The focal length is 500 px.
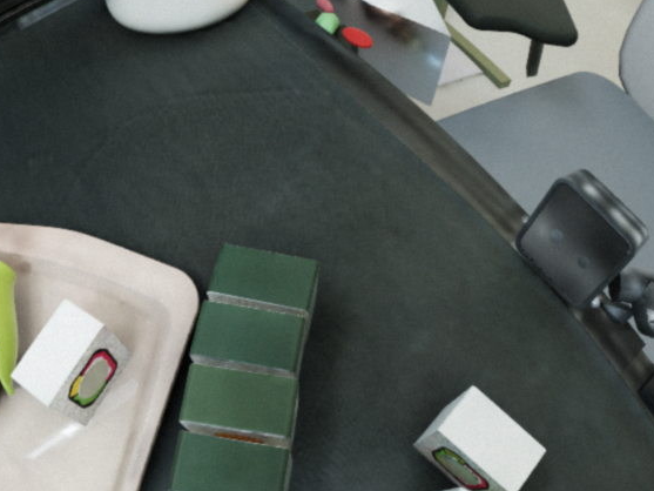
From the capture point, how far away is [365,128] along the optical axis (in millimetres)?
275

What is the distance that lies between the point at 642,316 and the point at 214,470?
0.196 m

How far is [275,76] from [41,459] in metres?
0.242

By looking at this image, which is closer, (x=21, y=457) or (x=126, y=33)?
(x=21, y=457)

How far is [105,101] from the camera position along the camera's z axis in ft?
0.917

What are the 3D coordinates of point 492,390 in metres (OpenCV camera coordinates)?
(0.072, 0.061, 0.203)

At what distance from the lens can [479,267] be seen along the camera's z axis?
0.234 metres

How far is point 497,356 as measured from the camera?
21.1 centimetres

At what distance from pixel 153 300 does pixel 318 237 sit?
81 mm

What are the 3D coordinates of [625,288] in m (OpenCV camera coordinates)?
(0.144, 0.016, 0.214)

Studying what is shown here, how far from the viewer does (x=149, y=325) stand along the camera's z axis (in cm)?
20.5

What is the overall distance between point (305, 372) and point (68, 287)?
11.8 centimetres

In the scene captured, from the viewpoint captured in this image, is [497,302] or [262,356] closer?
[262,356]

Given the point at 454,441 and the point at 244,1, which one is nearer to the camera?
the point at 454,441

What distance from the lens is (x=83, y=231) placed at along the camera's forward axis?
0.231 meters

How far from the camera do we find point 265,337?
0.169 metres

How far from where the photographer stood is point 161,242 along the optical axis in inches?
9.05
